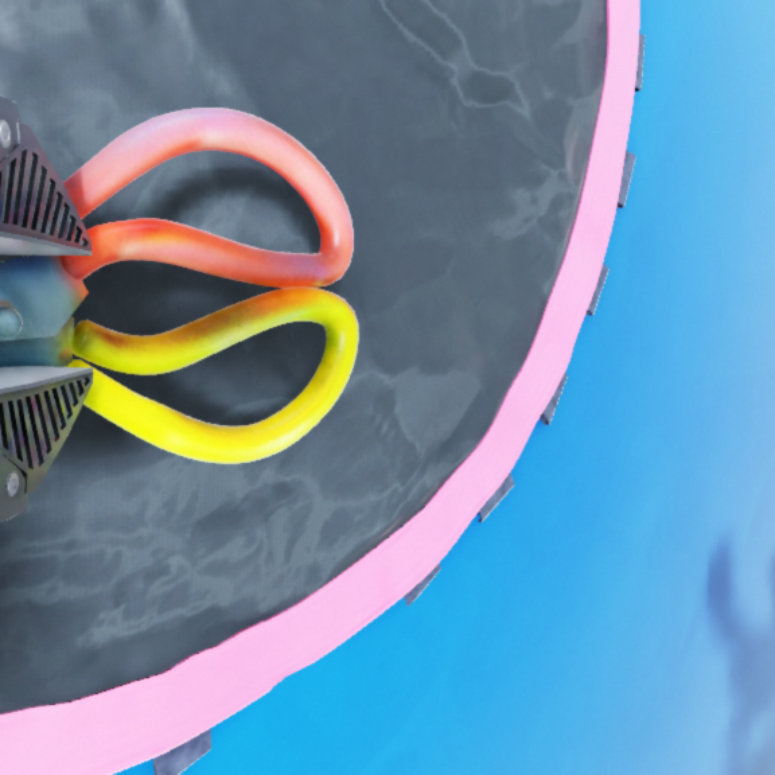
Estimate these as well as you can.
left-right and up-down from the gripper's centerline to the spot at pixel (474, 373): right: 15.0 centimetres, then down: 3.6 centimetres
wrist image vertical delta from the gripper's centerline to the spot at pixel (572, 411): down: 6.8 centimetres
the spot at pixel (572, 411) offset from gripper (L/R): right: 22.9 centimetres
